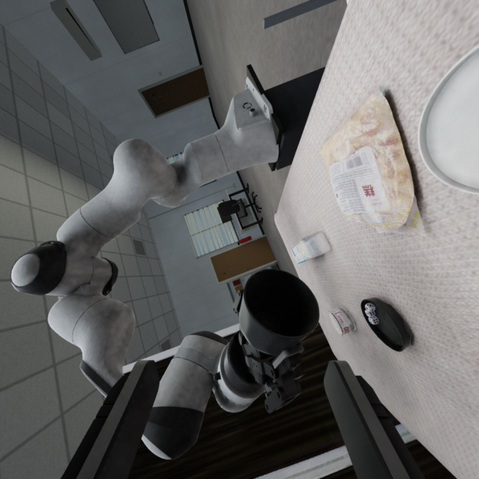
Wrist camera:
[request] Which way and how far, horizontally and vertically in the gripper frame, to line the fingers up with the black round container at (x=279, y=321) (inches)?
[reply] 1.9 in to the right, 3.5 in down.
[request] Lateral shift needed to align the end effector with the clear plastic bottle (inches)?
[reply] 6.2 in to the right.
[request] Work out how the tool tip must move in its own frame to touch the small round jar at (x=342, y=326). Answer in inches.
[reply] 9.6 in to the right, 10.5 in down, 9.9 in forward.
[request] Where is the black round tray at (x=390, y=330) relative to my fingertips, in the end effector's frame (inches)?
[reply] 9.6 in to the right, 6.2 in down, 5.8 in forward.
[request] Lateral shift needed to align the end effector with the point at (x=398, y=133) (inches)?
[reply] 5.9 in to the right.
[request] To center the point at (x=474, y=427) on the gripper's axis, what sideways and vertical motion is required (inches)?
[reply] 11.2 in to the right, 7.9 in down.
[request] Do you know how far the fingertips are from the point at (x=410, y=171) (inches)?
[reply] ~8.7 in.
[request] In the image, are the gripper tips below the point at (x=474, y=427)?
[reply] No.
